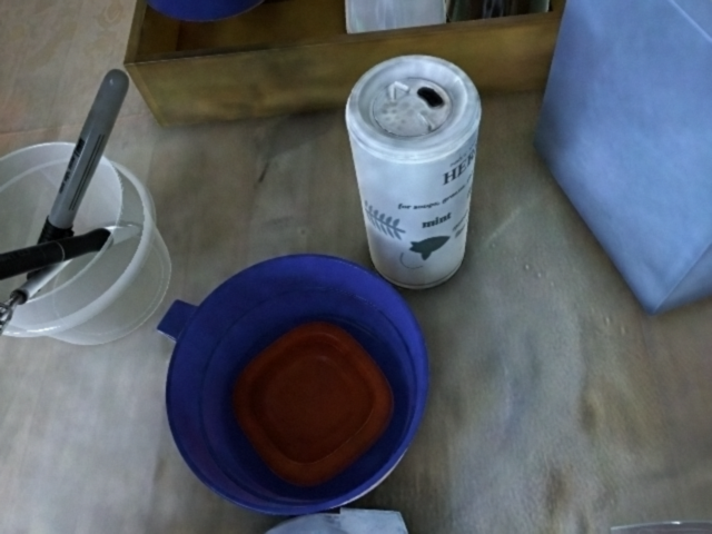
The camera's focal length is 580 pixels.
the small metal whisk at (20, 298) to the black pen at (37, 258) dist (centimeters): 3.9
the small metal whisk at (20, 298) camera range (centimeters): 22.5
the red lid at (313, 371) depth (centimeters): 27.3
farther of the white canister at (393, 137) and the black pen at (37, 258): black pen
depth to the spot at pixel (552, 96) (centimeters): 28.4
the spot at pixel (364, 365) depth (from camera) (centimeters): 26.5
